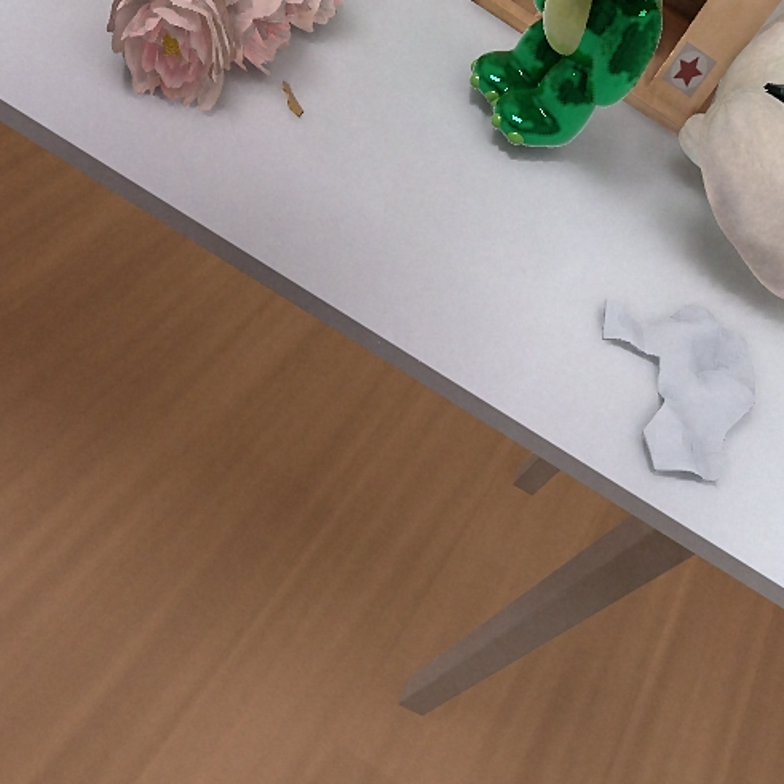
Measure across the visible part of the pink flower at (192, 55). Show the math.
True span ~ 7.1 cm
Endpoints: (122, 55), (236, 55)
Span in pixels = 236 - 122 = 114 px
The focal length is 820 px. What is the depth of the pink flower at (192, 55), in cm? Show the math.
Distance = focal length * true span / span in pixels = 820 * 7.1 / 114 = 51.1 cm
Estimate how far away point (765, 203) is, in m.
0.553
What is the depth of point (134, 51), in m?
0.507
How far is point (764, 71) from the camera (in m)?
0.623
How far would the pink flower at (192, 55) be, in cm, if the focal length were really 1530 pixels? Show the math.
Distance = focal length * true span / span in pixels = 1530 * 7.1 / 114 = 95.3 cm
